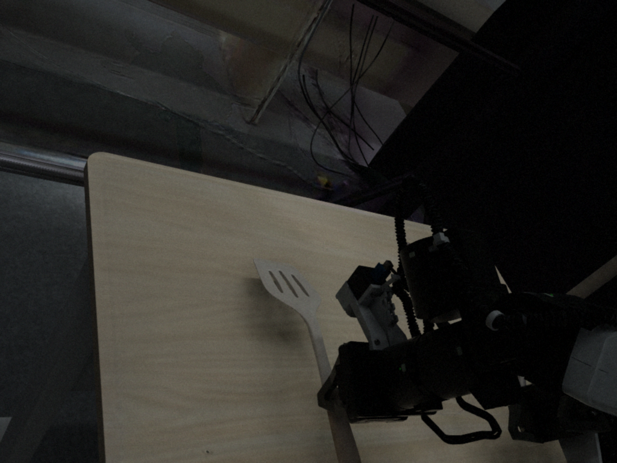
[request] So how far is the surface at [53, 400] from the slotted spatula seen at [309, 299], in centimetres? Roughly is fine.
[reply] 42 centimeters
[request] So how much further back is the slotted spatula seen at [309, 299] than the surface at [527, 357], then, in centimetres? Roughly is fine.
[reply] 29 centimeters
[request] Now determine: the surface at [391, 374] or the surface at [227, 442], which is farther from the camera?
[reply] The surface at [227, 442]
[request] What is the distance between the camera and the surface at [425, 228], in centimetres? Roughly is fine.
[reply] 106 centimeters
[request] Along the viewing direction, how far away is the surface at [355, 251], in centimetres? Roughly is fine.
[reply] 88 centimeters
[request] Range to the surface at [34, 391], in centimetres? Roughly is fine.
[reply] 78 centimeters
